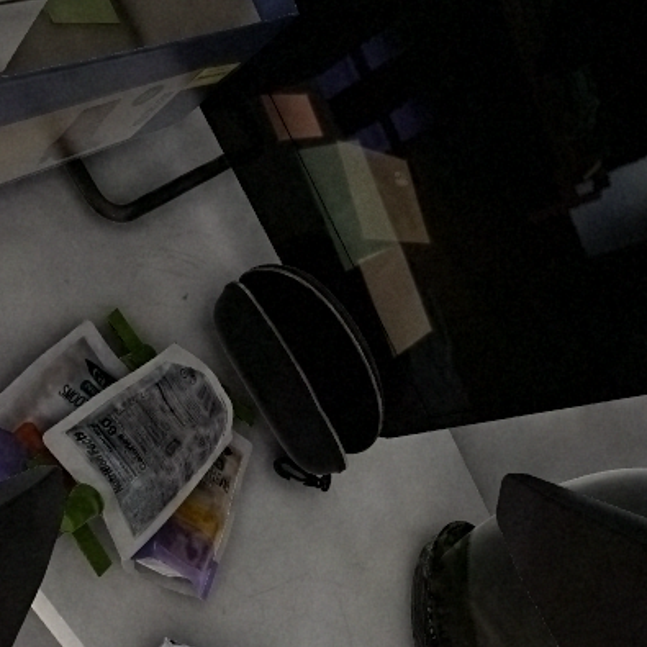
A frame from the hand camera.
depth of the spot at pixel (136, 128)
348 millimetres.

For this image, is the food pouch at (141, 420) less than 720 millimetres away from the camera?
Yes.

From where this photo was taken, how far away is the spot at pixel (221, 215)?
445 millimetres.

